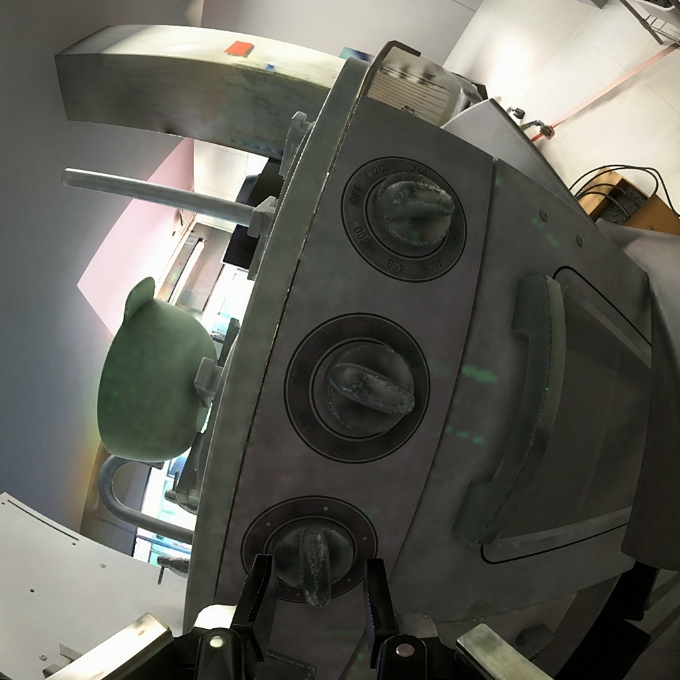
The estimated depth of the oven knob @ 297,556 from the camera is 4.3 inches.
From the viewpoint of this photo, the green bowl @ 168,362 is 6.8 inches away.
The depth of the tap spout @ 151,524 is 11.7 inches.
